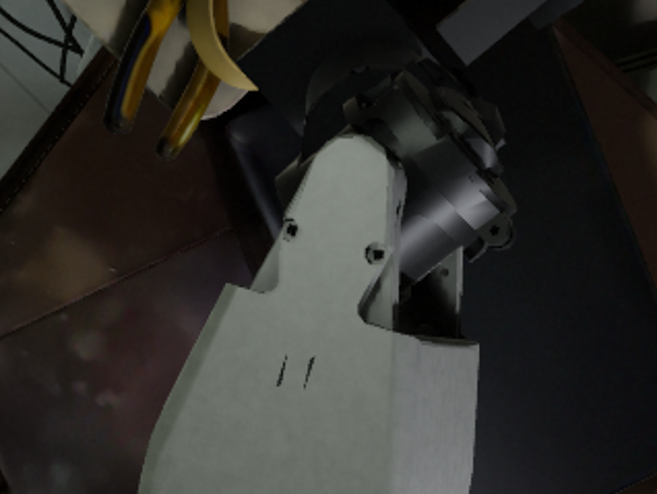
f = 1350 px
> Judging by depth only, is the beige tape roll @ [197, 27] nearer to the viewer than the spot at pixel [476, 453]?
yep
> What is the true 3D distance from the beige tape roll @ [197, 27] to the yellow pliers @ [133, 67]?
4.3 cm
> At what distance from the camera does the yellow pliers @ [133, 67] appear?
77.1 cm
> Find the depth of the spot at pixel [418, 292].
49.9 cm
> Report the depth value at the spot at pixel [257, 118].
85.9 cm
